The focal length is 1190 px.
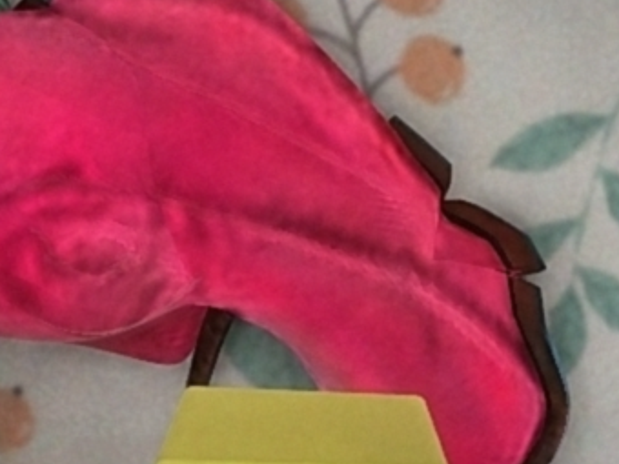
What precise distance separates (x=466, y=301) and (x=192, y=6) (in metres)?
0.107

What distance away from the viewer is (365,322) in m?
0.314

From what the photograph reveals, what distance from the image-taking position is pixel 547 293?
337 millimetres

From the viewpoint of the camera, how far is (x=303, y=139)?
31.3 centimetres

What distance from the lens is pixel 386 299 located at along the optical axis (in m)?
0.311

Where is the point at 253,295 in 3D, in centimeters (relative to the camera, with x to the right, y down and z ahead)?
(-1.5, 1.7, 31.1)

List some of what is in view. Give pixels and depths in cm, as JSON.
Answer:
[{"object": "pink cloth", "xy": [102, 117], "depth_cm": 29.6}]

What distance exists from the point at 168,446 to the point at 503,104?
0.690 feet

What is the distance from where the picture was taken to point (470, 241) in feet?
1.071

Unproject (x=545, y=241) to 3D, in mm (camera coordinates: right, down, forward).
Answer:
(67, 3, 335)

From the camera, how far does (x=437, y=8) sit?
1.079 ft

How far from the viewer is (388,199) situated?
31.7 centimetres

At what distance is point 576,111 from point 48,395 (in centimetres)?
17.1

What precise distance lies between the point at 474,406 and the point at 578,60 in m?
0.100

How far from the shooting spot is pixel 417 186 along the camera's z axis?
0.326 metres
